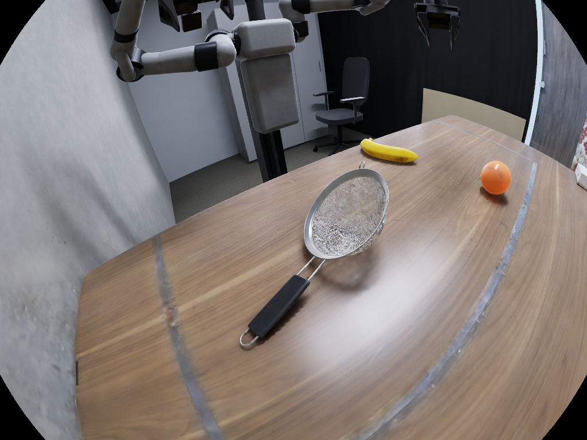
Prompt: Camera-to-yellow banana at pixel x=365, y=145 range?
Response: Roughly 54.4 centimeters.

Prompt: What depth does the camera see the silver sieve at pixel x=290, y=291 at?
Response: Roughly 26.2 centimeters.

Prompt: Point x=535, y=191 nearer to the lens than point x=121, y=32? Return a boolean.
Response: False

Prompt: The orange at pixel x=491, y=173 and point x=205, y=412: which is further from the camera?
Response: The orange at pixel x=491, y=173.

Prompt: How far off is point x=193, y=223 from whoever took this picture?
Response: Roughly 43.8 centimeters.

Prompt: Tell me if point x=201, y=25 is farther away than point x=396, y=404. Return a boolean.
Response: True

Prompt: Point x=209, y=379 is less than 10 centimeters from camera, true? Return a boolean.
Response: False

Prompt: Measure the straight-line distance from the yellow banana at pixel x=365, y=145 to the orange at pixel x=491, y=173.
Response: Roughly 31.7 centimeters.

